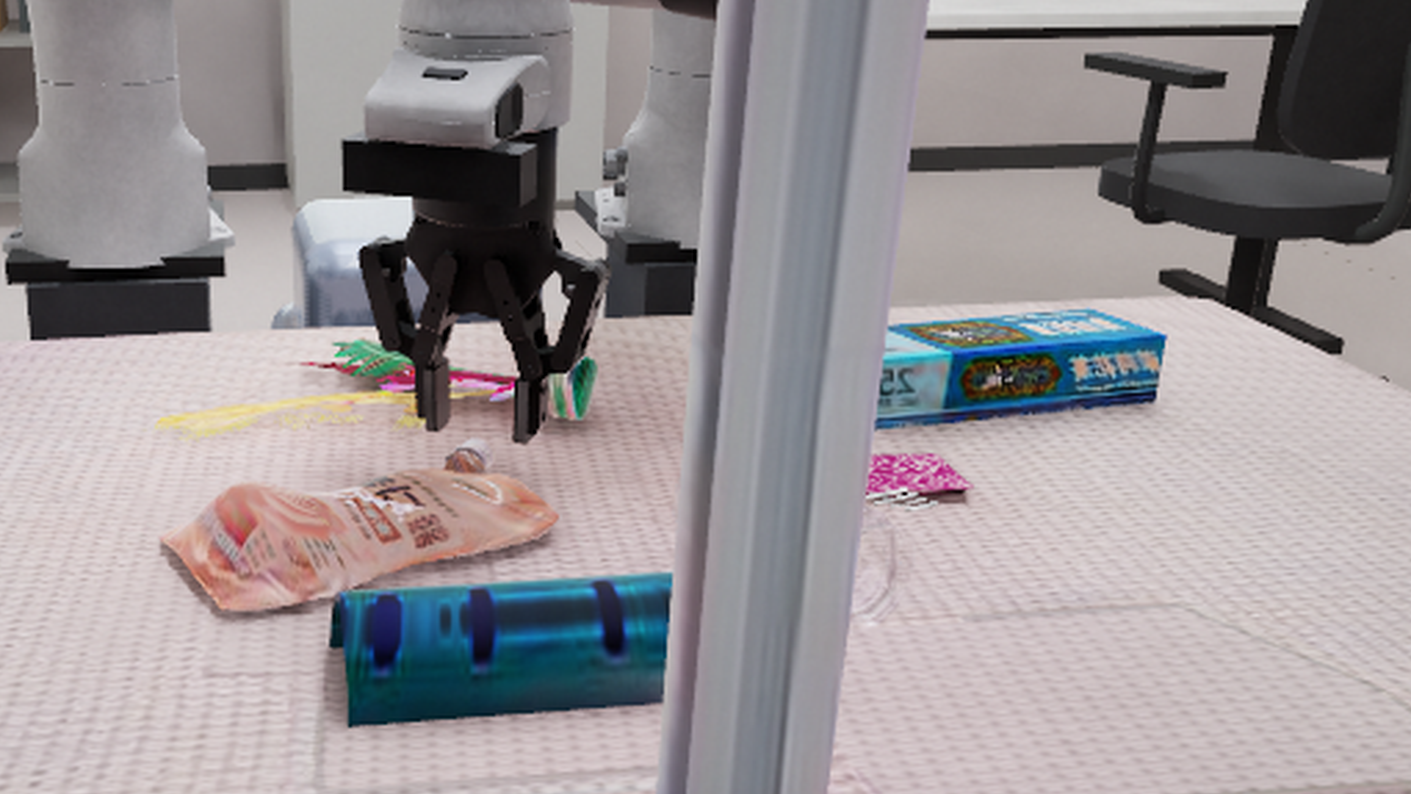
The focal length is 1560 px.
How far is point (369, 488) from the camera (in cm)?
80.2
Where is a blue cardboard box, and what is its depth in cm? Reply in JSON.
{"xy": [1058, 377], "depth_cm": 96.0}
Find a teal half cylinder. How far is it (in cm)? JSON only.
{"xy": [466, 637], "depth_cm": 63.1}
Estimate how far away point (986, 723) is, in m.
0.631
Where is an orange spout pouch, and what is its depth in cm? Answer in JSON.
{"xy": [358, 524], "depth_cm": 76.9}
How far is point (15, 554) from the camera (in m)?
0.769
